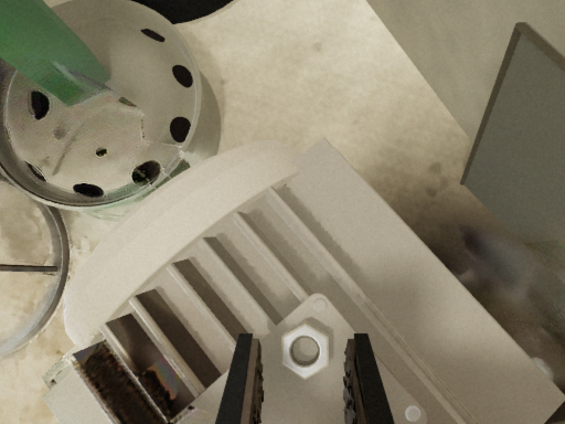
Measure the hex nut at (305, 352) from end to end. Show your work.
Real span ≈ 1.8 cm
Edges: (305, 321), (305, 379)
Span in pixels = 379 - 321 = 58 px
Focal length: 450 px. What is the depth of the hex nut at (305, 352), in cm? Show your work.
Depth = focal length × real span / span in pixels = 450 × 1.8 / 58 = 14.0 cm
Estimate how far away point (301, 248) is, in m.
0.20
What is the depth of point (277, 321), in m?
0.17
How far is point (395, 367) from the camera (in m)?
0.19
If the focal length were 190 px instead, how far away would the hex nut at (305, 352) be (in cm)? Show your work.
Depth = focal length × real span / span in pixels = 190 × 1.8 / 58 = 5.9 cm
